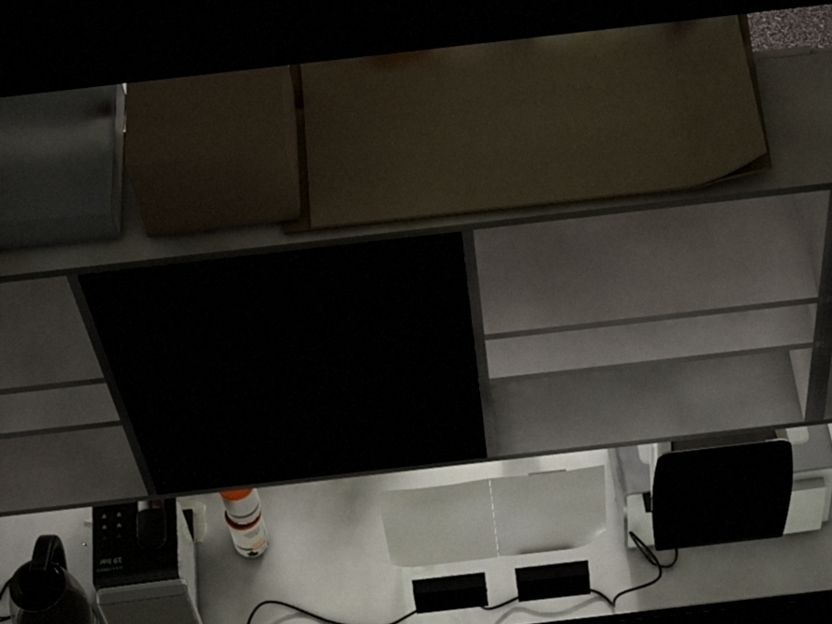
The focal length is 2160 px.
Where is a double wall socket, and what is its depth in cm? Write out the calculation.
Pixel: (573, 584)
Edges: (516, 584), (589, 576)
Span in the image = √((589 − 516)² + (584 − 576)²) = 73 px
Real span ≈ 14.4 cm
Distance = focal length × real span ÷ span in the image = 2160 × 14.4 ÷ 73 = 426.1 cm
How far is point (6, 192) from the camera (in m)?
3.338
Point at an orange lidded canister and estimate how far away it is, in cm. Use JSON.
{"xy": [234, 510], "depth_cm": 442.1}
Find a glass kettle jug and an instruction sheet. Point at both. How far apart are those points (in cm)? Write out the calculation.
Glass kettle jug: at (43, 614), depth ≈ 430.1 cm
Instruction sheet: at (521, 526), depth ≈ 411.5 cm
Difference across the image ≈ 96.8 cm
Depth difference = 430.1 − 411.5 = 18.6 cm
Distance = √(difference across the image² + depth difference²) = √(96.8² + 18.6²) = 98.6 cm
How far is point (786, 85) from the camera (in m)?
3.449
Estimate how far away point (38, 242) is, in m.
3.352
